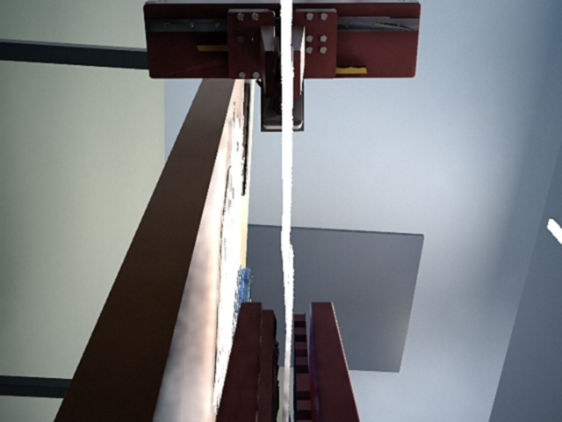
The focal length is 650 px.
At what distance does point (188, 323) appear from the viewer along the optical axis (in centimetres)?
29.5

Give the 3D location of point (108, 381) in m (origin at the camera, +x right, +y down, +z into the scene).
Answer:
(-0.059, 0.059, 0.223)

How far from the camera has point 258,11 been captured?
36.1 cm

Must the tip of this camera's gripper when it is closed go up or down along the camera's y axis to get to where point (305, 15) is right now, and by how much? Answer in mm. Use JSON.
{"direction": "up", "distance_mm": 136}

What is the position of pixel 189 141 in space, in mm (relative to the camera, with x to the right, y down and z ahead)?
(-64, -48, 449)

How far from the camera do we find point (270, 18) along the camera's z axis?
363 mm

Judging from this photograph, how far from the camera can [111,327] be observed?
0.823 ft

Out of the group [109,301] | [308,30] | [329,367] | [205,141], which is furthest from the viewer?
[205,141]

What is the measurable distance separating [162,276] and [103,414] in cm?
8.7

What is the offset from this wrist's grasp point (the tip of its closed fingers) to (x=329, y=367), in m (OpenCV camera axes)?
(0.006, -0.003, -0.021)

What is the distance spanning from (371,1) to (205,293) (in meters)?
0.198

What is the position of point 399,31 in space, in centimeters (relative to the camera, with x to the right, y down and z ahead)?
(7.0, -10.5, 37.9)

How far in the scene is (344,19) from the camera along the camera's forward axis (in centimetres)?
37.2

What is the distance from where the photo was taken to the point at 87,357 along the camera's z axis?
0.767 ft

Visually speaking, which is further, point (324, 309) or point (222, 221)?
point (222, 221)

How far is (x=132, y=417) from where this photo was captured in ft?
0.684

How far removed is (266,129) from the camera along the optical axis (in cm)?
40.3

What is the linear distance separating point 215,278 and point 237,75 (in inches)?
6.49

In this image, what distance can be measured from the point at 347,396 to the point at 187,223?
0.250 meters

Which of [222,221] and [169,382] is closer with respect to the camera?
[169,382]

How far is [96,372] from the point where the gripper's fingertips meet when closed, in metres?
0.129

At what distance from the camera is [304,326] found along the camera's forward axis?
0.370 ft

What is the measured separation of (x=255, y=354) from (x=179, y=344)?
17.0 centimetres

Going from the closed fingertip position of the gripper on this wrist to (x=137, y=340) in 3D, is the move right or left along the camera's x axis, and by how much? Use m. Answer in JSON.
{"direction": "left", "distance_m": 0.055}

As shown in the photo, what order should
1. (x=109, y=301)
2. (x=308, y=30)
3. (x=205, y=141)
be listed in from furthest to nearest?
1. (x=205, y=141)
2. (x=308, y=30)
3. (x=109, y=301)

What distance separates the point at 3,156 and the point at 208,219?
1736 mm

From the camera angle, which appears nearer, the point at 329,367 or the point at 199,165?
the point at 329,367
